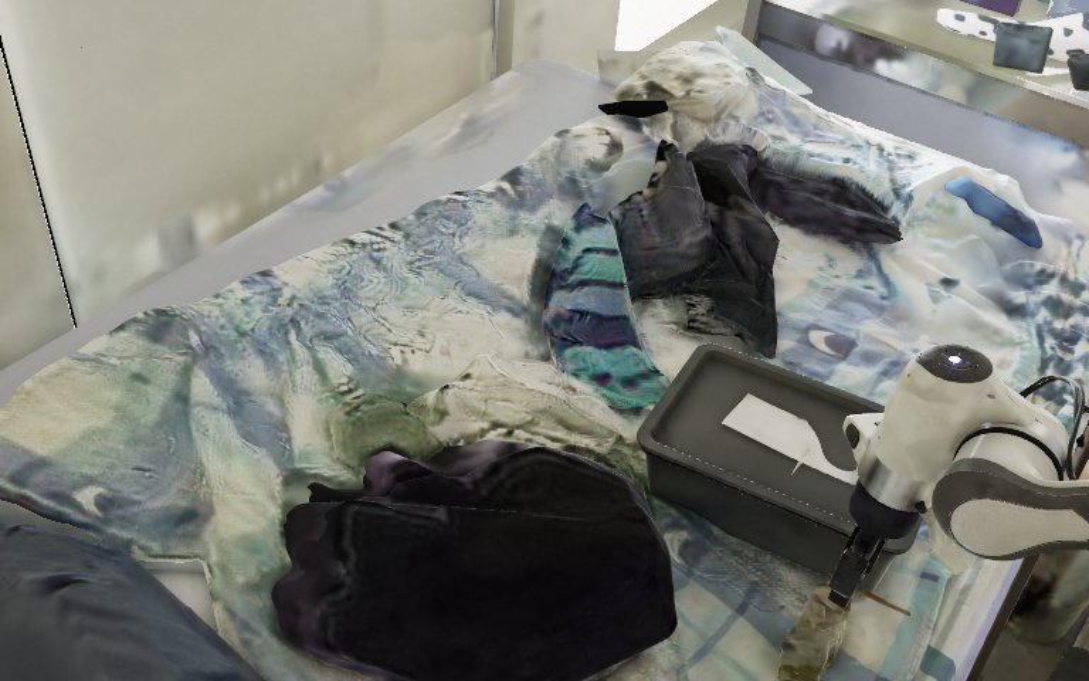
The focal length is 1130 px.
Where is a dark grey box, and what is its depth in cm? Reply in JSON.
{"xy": [757, 514], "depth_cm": 146.9}
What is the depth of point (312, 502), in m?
1.45
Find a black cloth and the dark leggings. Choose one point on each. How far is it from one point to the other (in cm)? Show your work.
Black cloth: at (464, 518), depth ≈ 134.5 cm
Dark leggings: at (821, 199), depth ≈ 205.0 cm
Difference in the image plane ≈ 76.2 cm
Depth difference = 205.0 − 134.5 = 70.5 cm
Total distance = √(difference in the image plane² + depth difference²) = √(76.2² + 70.5²) = 103.8 cm
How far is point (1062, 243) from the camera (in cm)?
210.3
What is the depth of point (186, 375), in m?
1.57
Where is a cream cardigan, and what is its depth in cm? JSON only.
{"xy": [679, 84], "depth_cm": 221.6}
